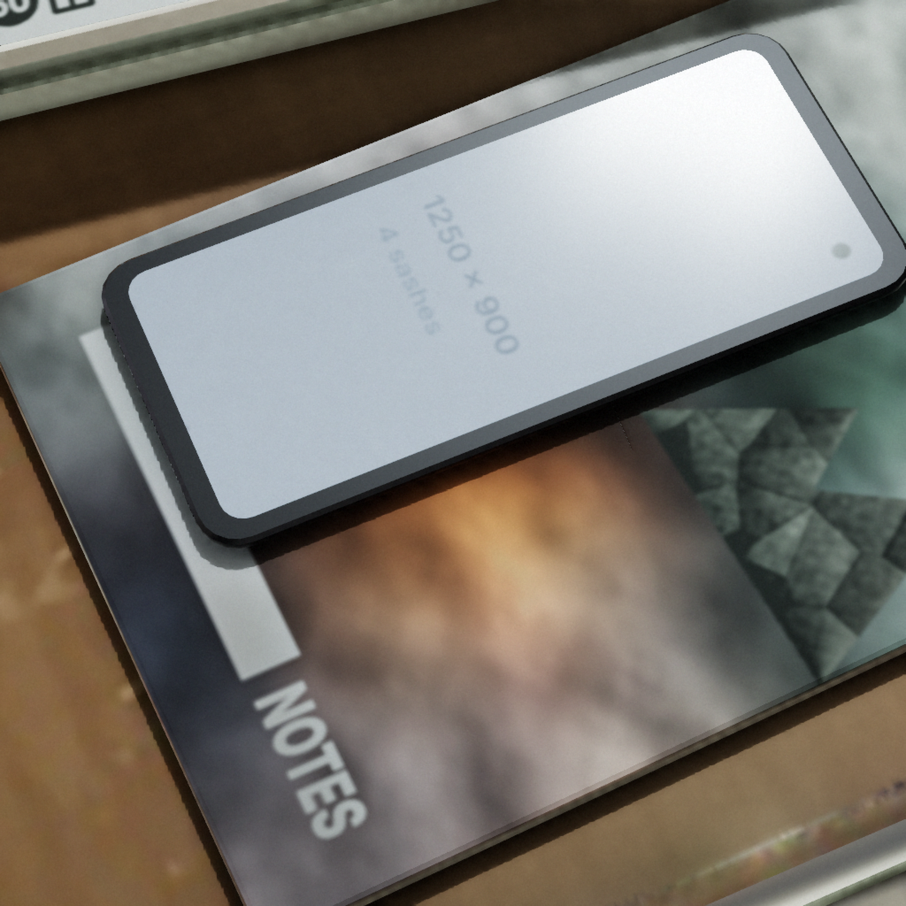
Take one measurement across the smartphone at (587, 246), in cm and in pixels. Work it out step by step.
Actual size ≈ 18.3 cm
Endpoints: (151, 418), (844, 145)
Apparent size = √((844 - 151)² + (418 - 145)²) = 745 px
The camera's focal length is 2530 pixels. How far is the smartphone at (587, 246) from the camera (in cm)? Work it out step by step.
Distance from the camera = focal length · actual size / apparent size = 2530 · 18.3 / 745 = 62.1 cm
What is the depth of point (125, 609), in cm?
57.7
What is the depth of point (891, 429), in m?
0.594
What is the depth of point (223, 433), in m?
0.591
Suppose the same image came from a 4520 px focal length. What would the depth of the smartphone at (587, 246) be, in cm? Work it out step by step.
Distance from the camera = focal length · actual size / apparent size = 4520 · 18.3 / 745 = 111.0 cm
